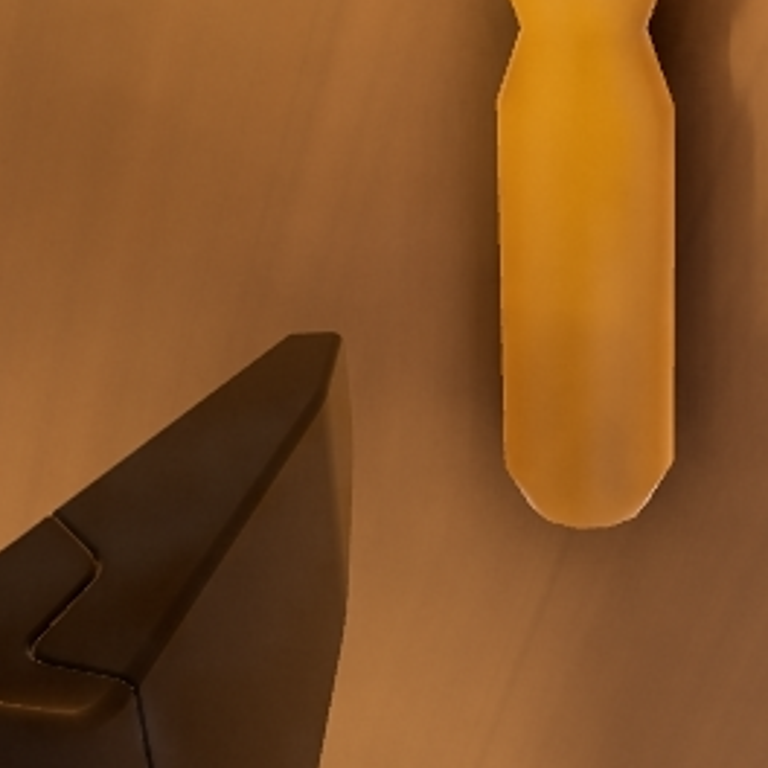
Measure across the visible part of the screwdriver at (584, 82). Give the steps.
Physical span ≈ 1.4 cm
Edges: (503, 82), (665, 82)
Span in the image = 665 - 503 = 162 px
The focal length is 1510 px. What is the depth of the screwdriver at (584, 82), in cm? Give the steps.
Depth = focal length × physical span / span in the image = 1510 × 1.4 / 162 = 13.0 cm
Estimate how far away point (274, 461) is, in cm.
8.6
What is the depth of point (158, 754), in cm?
6.6
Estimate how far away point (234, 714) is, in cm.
7.8
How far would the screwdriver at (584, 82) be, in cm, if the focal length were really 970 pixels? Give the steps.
Depth = focal length × physical span / span in the image = 970 × 1.4 / 162 = 8.4 cm
